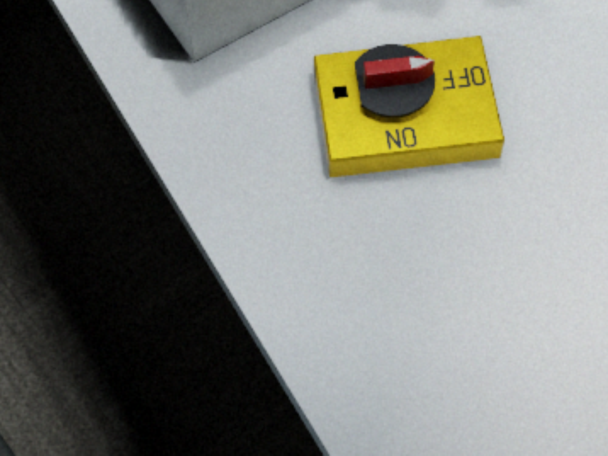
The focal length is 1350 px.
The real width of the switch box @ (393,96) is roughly 0.147 metres.
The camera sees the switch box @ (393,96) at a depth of 1.129 metres.
